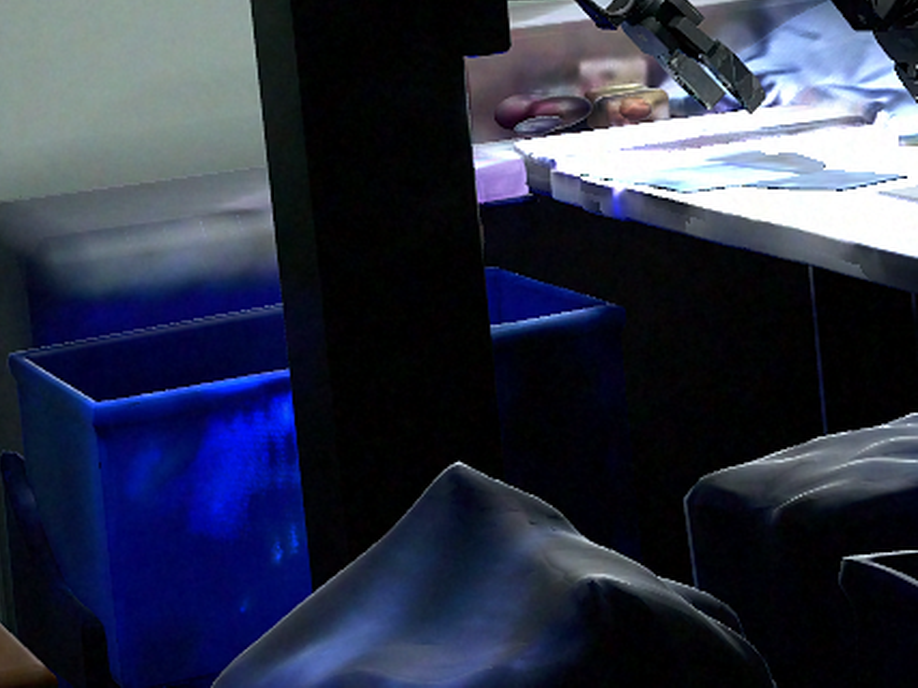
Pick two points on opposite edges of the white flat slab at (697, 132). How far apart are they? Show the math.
Real size ≈ 38.8 cm
Endpoints: (524, 157), (846, 111)
Apparent size = sqrt((846 - 524)^2 + (157 - 111)^2) = 325 px
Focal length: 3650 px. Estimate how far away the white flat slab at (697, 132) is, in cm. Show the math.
Depth = focal length * real size / apparent size = 3650 * 38.8 / 325 = 435.8 cm
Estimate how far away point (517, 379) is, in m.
3.962
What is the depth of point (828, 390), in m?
4.131
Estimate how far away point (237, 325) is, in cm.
427.0
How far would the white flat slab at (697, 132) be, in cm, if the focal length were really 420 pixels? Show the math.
Depth = focal length * real size / apparent size = 420 * 38.8 / 325 = 50.1 cm
